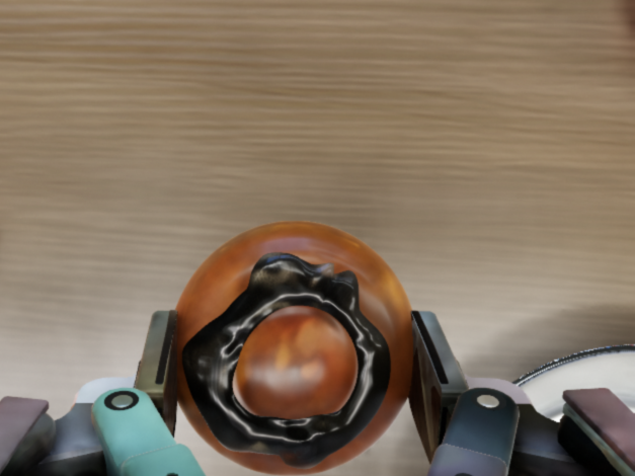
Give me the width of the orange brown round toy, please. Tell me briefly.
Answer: 0.057 m, roughly.
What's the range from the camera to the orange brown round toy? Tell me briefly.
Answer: Depth: 0.184 m.
